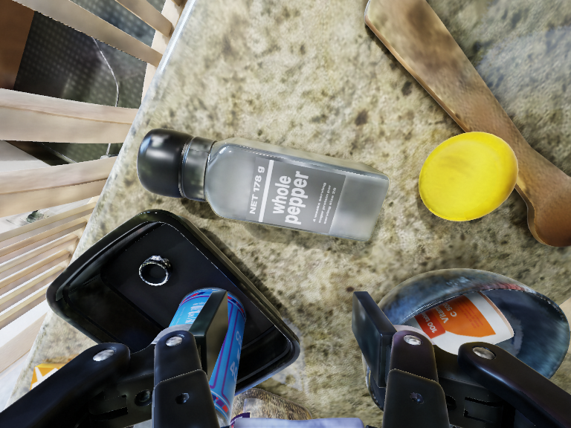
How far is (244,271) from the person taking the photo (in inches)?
10.16

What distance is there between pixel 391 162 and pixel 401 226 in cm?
6.7

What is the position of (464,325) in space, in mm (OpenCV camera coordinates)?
(170, 106, 232)

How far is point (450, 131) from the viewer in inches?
8.35

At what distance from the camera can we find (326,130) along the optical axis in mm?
208

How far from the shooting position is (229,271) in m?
0.207

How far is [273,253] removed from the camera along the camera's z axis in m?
0.251

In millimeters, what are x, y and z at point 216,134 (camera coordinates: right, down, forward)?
(-58, -67, 206)

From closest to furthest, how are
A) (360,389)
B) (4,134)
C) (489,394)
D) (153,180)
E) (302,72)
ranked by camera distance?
(489,394)
(153,180)
(302,72)
(4,134)
(360,389)

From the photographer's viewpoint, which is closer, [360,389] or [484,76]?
[484,76]

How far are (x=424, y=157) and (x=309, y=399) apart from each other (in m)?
0.344

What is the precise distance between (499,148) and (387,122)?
0.080 meters

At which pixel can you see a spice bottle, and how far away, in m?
[273,176], 0.165 m

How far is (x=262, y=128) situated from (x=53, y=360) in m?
0.371

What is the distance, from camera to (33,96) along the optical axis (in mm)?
247

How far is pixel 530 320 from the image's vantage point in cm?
24.8

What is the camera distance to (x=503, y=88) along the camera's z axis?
20.1 cm

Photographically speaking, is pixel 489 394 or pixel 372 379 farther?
pixel 372 379
